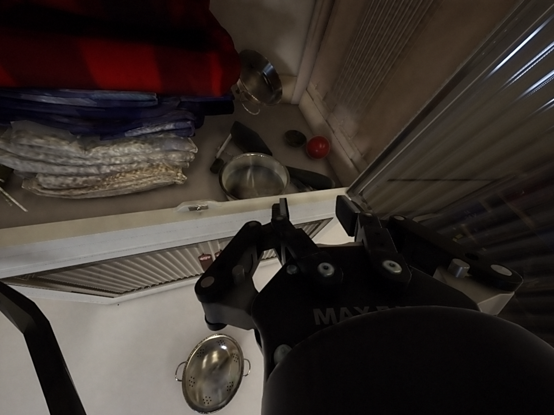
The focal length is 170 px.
Tell me the distance from the viewpoint to the black utensil at pixel (251,142). 27.2 centimeters.
Please report the distance between the lens and the folded cloth at pixel (42,170). 15.0 centimeters.
Who's farther from the camera here, the spot at pixel (174,77) or the spot at pixel (188,301)? The spot at pixel (188,301).
So how far away from us is the spot at pixel (69,361) in this picture? 31.4 centimeters.
closer to camera: the spot at pixel (109,154) or the red ball at pixel (317,144)? The spot at pixel (109,154).
How far do you reckon the small colander at pixel (215,384) is from the round metal container at pixel (253,80)? 53.4 centimeters.
Need the farther of the spot at pixel (48,174) and the small colander at pixel (215,384) from the camera. The small colander at pixel (215,384).
